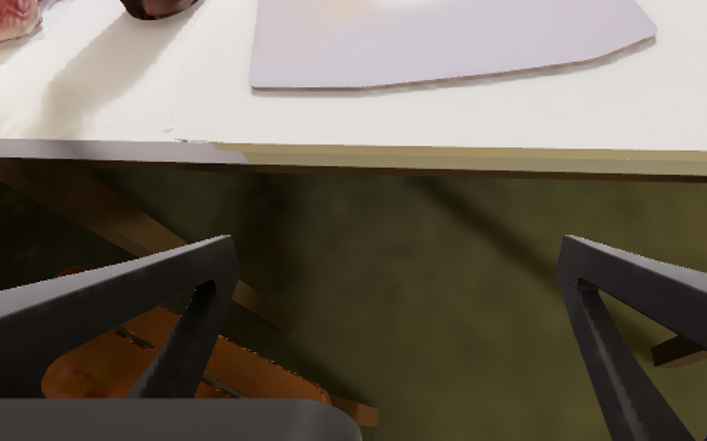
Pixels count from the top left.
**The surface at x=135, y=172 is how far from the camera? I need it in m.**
1.445

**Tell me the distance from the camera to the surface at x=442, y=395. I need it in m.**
0.862

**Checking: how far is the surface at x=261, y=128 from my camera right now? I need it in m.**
0.250

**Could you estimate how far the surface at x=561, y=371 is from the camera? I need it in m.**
0.816

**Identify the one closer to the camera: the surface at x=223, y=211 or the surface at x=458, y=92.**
surface at x=458, y=92

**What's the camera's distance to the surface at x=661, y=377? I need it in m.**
0.757

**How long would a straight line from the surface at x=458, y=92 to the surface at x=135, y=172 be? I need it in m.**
1.459

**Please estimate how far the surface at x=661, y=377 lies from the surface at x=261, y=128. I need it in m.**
0.971

